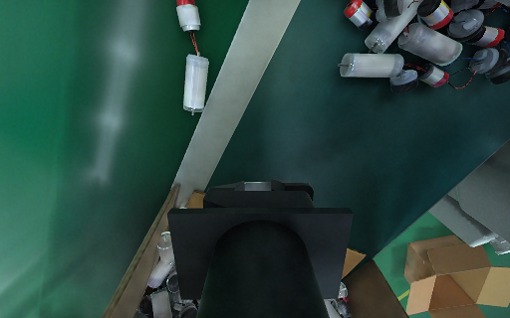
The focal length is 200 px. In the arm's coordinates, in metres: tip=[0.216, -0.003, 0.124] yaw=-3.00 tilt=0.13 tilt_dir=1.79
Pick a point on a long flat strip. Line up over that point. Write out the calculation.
Long flat strip: pixel (260, 47)
Where the gripper would land: (257, 167)
Error right in the image ≈ 0.003 m
Error up in the image ≈ 0.133 m
Image right, in the arm's axes = (cos(yaw), sin(yaw)) = (cos(-3.00), sin(-3.00)) = (-0.990, -0.141)
Image up, in the arm's axes = (-sin(yaw), cos(yaw)) = (0.141, -0.990)
Move = error right × image right + error up × image up = 0.003 × (-0.990, -0.141) + 0.133 × (0.141, -0.990) = (0.016, -0.132) m
Goal = tip + move = (0.216, -0.003) + (0.016, -0.132) = (0.232, -0.135) m
Length of the move = √(0.016² + (-0.132)²) = 0.133 m
Already lined up (within 0.02 m)? 0.133 ≥ 0.02, so no
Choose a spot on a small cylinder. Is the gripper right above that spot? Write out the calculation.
Small cylinder: pixel (488, 35)
Where the gripper would land: (257, 167)
Error right in the image ≈ 0.206 m
Error up in the image ≈ 0.141 m
Image right, in the arm's axes = (cos(yaw), sin(yaw)) = (cos(-3.00), sin(-3.00)) = (-0.990, -0.141)
Image up, in the arm's axes = (-sin(yaw), cos(yaw)) = (0.141, -0.990)
Move = error right × image right + error up × image up = 0.206 × (-0.990, -0.141) + 0.141 × (0.141, -0.990) = (-0.184, -0.169) m
Goal = tip + move = (0.216, -0.003) + (-0.184, -0.169) = (0.032, -0.172) m
Length of the move = √((-0.184)² + (-0.169)²) = 0.250 m
Lined up (within 0.02 m)? 0.250 ≥ 0.02, so no
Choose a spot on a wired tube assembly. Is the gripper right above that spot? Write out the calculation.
Wired tube assembly: pixel (191, 94)
Where the gripper would land: (257, 167)
Error right in the image ≈ -0.064 m
Error up in the image ≈ 0.091 m
Image right, in the arm's axes = (cos(yaw), sin(yaw)) = (cos(-3.00), sin(-3.00)) = (-0.990, -0.141)
Image up, in the arm's axes = (-sin(yaw), cos(yaw)) = (0.141, -0.990)
Move = error right × image right + error up × image up = -0.064 × (-0.990, -0.141) + 0.091 × (0.141, -0.990) = (0.076, -0.081) m
Goal = tip + move = (0.216, -0.003) + (0.076, -0.081) = (0.292, -0.084) m
Length of the move = √(0.076² + (-0.081)²) = 0.111 m
Lined up (within 0.02 m)? 0.111 ≥ 0.02, so no
